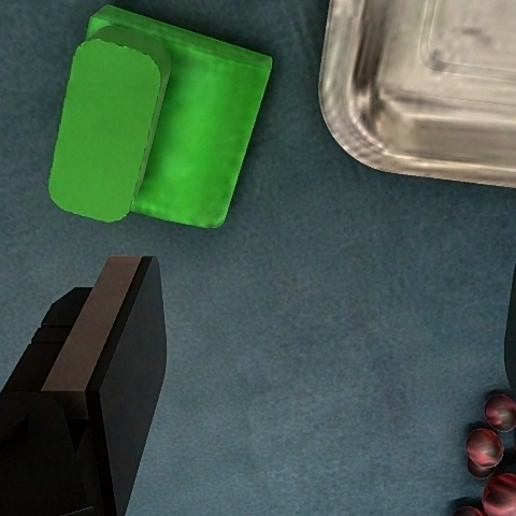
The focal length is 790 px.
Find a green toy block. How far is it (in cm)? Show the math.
Position in the image: (183, 143)
Edges: (125, 215), (182, 29)
Apparent size = √((182 − 125)² + (215 − 29)²) = 195 px
True size ≈ 7.0 cm
Depth = focal length × true size ÷ apparent size = 790 × 7.0 ÷ 195 = 28.4 cm
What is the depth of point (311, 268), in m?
0.336
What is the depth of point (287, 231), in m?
0.328
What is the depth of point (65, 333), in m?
0.107
